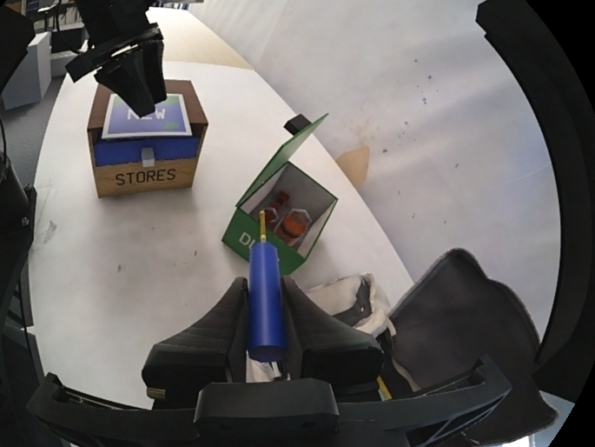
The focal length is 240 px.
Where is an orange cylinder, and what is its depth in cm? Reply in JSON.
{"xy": [287, 230], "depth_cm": 39.3}
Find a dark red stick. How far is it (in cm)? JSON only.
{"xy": [282, 196], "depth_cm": 46.3}
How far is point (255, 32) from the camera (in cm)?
87.8
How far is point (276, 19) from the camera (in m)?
0.750
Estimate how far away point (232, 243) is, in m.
0.375
